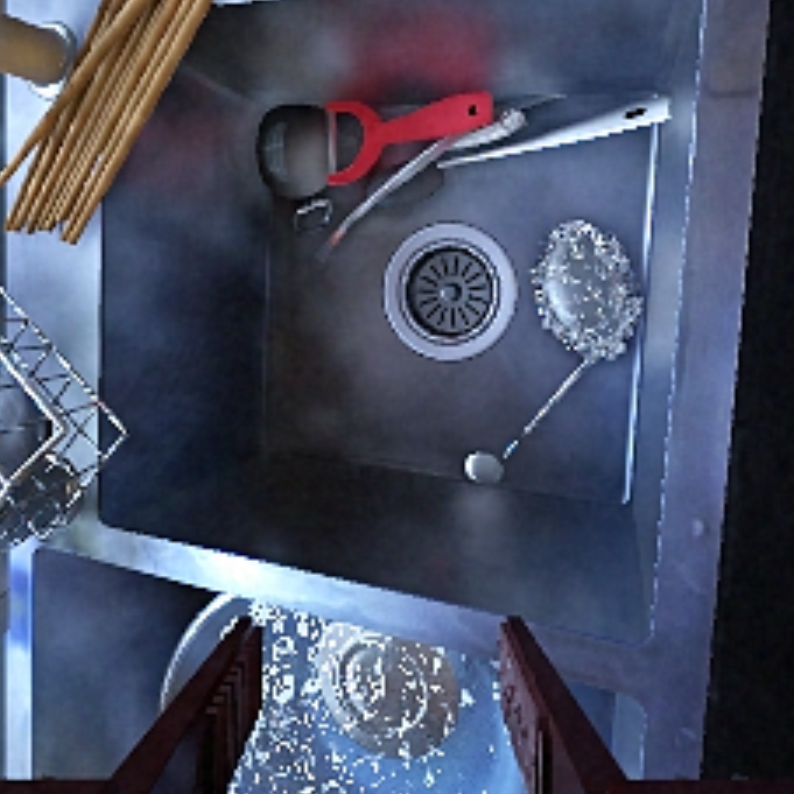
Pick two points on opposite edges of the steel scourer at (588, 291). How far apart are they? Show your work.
Actual size ≈ 7.0 cm
Edge pixels: (537, 304), (634, 280)
Size in the image = √((634 - 537)² + (304 - 280)²) = 100 px
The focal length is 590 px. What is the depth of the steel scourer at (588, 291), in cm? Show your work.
Distance from the camera = focal length × actual size / size in the image = 590 × 7.0 / 100 = 41.3 cm
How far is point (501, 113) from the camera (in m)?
0.453
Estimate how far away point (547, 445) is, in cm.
46.4
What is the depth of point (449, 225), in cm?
47.9
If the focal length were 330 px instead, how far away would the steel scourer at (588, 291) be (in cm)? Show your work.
Distance from the camera = focal length × actual size / size in the image = 330 × 7.0 / 100 = 23.1 cm
